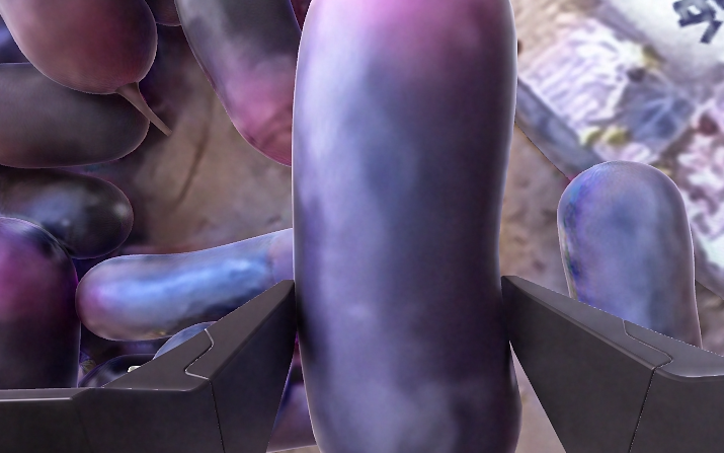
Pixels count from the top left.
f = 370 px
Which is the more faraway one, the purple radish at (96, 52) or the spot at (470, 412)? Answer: purple radish at (96, 52)
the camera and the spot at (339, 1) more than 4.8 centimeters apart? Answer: yep
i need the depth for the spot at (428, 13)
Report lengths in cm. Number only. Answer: 7.4
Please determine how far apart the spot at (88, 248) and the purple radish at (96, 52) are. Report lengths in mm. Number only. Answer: 128
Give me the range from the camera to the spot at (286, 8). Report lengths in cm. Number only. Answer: 20.2
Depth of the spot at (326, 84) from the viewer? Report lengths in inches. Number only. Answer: 3.2
